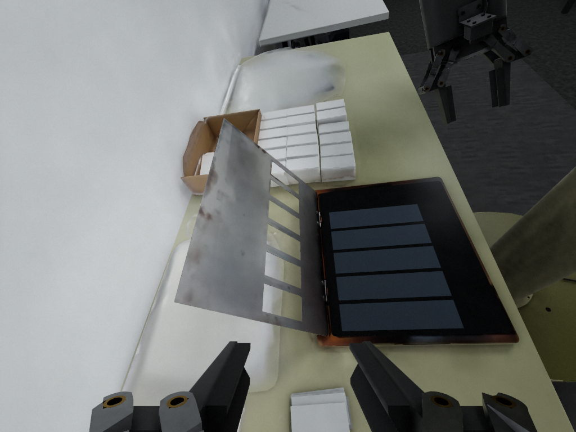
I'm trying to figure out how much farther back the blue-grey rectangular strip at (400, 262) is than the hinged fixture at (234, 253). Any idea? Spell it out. Five inches
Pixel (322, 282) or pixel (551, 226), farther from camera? Pixel (551, 226)
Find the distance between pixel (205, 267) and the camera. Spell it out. Ten inches
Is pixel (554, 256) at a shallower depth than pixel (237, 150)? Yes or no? No
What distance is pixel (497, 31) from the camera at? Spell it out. Thirteen inches
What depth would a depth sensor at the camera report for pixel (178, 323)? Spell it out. Seventeen inches
